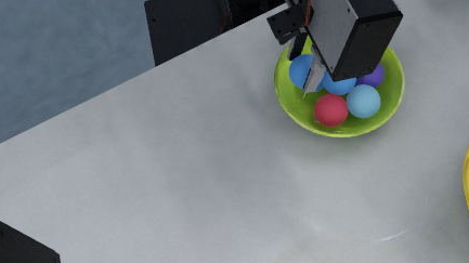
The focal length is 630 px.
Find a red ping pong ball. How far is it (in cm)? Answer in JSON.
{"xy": [334, 115], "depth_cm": 72.5}
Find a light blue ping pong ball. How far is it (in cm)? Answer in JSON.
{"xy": [367, 95], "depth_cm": 72.3}
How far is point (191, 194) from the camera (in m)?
0.749
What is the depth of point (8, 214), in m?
0.767
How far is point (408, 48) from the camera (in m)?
0.804
